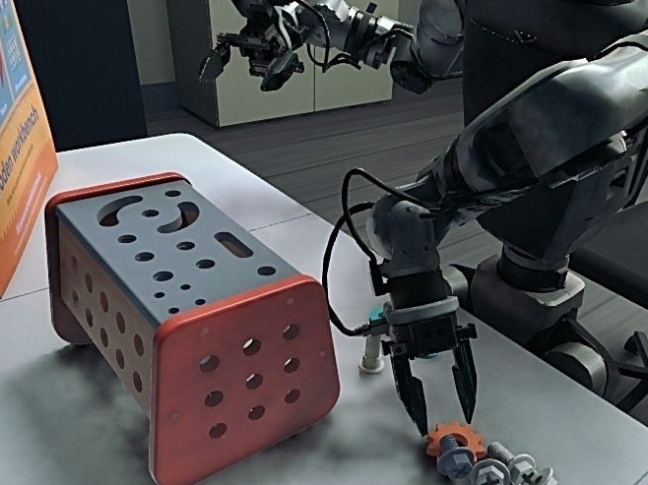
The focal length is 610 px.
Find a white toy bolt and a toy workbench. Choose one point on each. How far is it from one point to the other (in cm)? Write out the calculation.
White toy bolt: pixel (486, 480), depth ≈ 50.9 cm
Toy workbench: pixel (158, 294), depth ≈ 45.0 cm
Offset across the image ≈ 29.4 cm
Depth offset = 50.9 − 45.0 = 5.9 cm
Total distance = √(offset across the image² + depth offset²) = √(29.4² + 5.9²) = 30.0 cm
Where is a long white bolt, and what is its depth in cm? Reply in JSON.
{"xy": [528, 474], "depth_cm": 51.6}
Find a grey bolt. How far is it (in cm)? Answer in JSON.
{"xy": [456, 461], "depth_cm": 51.5}
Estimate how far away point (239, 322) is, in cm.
44.7
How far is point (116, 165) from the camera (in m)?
0.996
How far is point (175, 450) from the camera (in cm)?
46.8
